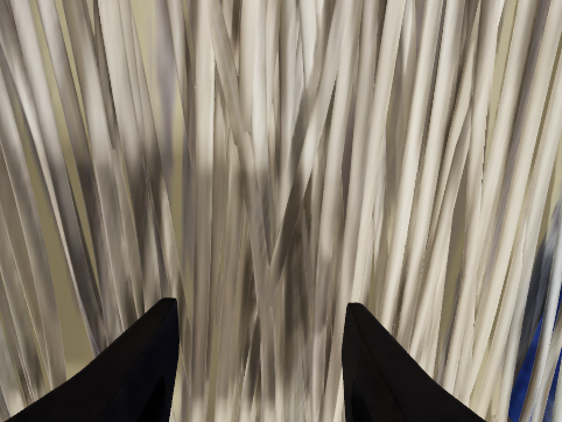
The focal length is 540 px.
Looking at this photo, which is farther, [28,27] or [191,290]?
[191,290]

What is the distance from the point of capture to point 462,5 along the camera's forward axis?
0.302ft

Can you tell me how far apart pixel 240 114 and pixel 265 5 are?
0.066 feet

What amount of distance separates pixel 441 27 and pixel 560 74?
2.6cm

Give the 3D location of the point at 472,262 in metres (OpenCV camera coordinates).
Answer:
(0.044, 0.012, 0.125)

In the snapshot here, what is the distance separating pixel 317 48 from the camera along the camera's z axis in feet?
0.33

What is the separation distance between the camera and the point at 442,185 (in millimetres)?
115

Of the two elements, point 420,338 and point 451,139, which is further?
point 420,338

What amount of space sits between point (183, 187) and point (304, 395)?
6.9cm

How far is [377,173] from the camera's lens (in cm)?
11.1

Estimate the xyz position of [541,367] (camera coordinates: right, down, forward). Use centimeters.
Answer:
(7.3, 4.3, 15.4)

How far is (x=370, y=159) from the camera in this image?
0.356ft

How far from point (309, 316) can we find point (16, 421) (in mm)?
79

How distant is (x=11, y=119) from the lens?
10.3cm

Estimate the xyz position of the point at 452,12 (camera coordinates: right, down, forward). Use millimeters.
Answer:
(30, -35, 92)

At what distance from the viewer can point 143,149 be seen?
0.368 feet

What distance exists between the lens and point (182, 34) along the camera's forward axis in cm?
10.0

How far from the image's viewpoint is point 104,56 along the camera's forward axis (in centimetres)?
10.2

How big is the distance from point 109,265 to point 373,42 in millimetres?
73

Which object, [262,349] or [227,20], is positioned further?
[262,349]

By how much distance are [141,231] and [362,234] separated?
1.84 inches
